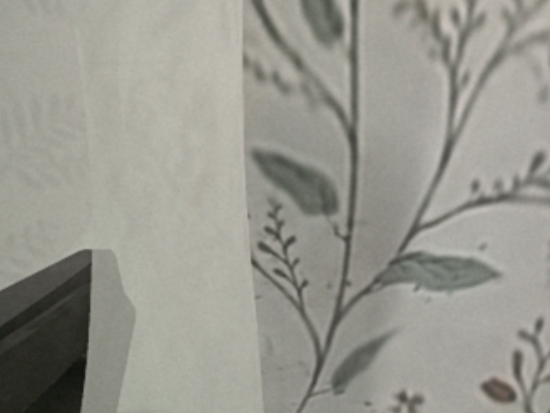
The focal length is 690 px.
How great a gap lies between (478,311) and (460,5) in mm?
78

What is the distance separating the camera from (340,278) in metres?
0.173

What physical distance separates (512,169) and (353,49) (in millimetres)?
44

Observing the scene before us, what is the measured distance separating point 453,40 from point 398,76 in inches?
0.53

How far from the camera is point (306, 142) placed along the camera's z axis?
0.506 ft

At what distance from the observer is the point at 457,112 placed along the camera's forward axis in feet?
0.472

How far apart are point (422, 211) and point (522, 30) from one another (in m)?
0.047

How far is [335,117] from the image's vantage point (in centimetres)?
15.0

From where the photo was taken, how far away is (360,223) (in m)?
0.163

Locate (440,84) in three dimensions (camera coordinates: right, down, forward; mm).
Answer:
(35, -25, 141)

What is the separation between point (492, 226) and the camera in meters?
0.157

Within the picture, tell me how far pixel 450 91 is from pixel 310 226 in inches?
1.86

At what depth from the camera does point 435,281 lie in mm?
168

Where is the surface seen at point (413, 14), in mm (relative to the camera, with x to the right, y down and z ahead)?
(28, -38, 134)

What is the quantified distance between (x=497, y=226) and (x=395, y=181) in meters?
0.027

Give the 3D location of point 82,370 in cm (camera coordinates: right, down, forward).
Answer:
(-2.4, 2.1, 9.1)

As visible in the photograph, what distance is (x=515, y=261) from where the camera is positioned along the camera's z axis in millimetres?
161

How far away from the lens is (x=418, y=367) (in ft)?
0.605
